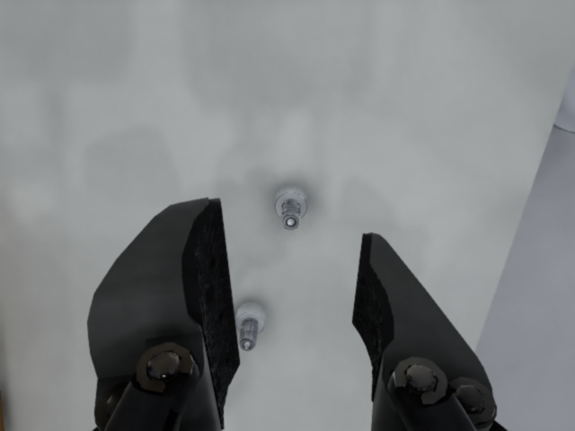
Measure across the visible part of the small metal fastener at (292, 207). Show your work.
Actual size ≈ 1.3 cm
Edges: (274, 207), (307, 207)
Size in the image = 307 - 274 = 33 px
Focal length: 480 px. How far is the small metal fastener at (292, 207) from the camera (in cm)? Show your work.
Depth = focal length × actual size / size in the image = 480 × 1.3 / 33 = 18.9 cm
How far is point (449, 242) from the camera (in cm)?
20.0
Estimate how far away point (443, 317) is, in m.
0.100
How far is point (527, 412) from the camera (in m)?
1.128
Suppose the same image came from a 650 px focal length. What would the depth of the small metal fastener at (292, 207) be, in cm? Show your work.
Depth = focal length × actual size / size in the image = 650 × 1.3 / 33 = 25.6 cm
